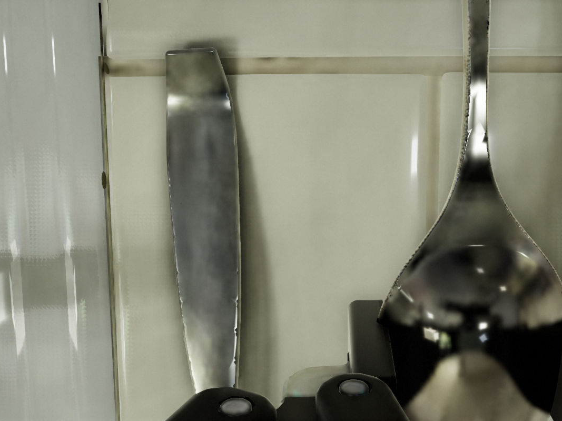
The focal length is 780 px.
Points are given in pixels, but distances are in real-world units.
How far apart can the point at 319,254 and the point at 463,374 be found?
58 mm

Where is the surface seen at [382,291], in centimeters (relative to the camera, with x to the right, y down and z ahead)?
(2.5, 2.0, 19.4)

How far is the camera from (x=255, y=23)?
18.5 cm

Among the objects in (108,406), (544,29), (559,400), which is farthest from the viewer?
(108,406)

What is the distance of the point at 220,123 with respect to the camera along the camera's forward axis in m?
0.187

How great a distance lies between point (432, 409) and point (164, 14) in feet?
0.355

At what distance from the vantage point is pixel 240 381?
7.86 inches

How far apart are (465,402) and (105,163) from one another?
102 millimetres

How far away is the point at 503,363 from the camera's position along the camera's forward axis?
0.143 m

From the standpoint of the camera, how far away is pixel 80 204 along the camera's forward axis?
7.73 inches

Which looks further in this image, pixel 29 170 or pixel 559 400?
pixel 29 170

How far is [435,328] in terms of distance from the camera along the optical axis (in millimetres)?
144

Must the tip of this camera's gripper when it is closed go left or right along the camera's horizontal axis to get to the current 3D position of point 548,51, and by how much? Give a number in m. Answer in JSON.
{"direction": "right", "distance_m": 0.025}

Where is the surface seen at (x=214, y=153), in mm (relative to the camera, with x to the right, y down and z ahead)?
(-16, -14, 186)

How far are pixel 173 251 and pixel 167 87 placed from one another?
0.041 m

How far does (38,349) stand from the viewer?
207 millimetres

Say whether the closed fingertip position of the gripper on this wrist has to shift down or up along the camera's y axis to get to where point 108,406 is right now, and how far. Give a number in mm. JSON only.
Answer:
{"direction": "down", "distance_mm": 23}

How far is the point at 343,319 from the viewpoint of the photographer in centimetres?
19.6

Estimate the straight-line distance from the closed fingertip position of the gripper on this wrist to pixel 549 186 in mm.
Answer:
48

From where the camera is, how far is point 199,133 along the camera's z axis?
0.612 ft

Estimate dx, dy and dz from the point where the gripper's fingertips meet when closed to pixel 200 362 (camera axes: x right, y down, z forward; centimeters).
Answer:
(-5.7, 0.8, 1.8)

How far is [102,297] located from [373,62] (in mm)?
90

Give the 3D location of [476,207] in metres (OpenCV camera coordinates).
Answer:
(0.037, -0.001, 0.148)

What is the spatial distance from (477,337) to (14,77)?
12.7cm

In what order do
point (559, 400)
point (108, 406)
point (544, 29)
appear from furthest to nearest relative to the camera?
point (108, 406), point (544, 29), point (559, 400)

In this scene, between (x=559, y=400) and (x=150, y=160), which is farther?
(x=150, y=160)

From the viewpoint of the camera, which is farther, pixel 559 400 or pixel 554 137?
pixel 554 137
